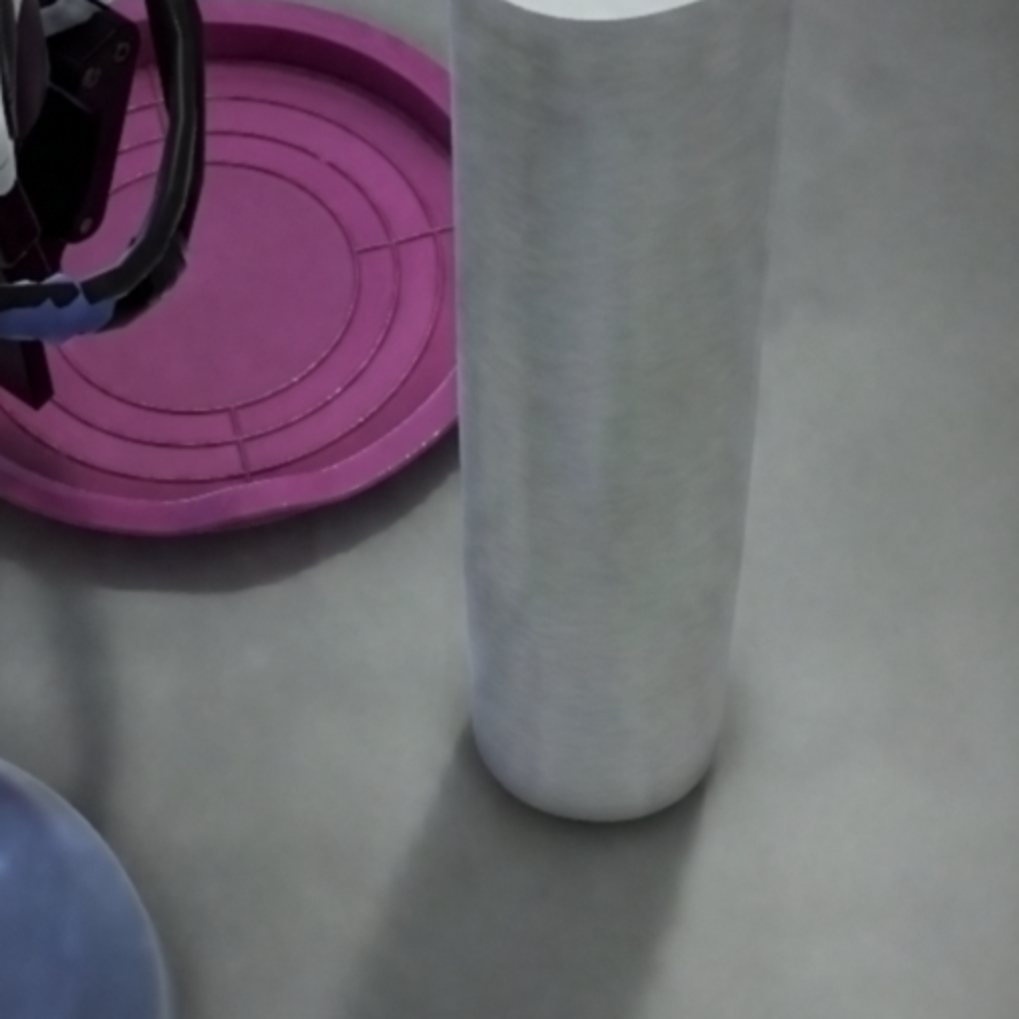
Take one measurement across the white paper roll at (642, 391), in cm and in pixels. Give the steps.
True size ≈ 6.0 cm
Edge pixels: (457, 391), (759, 391)
Size in the image = 759 - 457 = 302 px
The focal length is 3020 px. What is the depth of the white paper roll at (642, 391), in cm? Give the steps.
Depth = focal length × true size / size in the image = 3020 × 6.0 / 302 = 60.0 cm
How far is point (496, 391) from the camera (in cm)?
57.9
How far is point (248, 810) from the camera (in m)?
0.727
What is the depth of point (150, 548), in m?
0.767
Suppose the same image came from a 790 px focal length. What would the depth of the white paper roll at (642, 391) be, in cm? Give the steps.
Depth = focal length × true size / size in the image = 790 × 6.0 / 302 = 15.7 cm
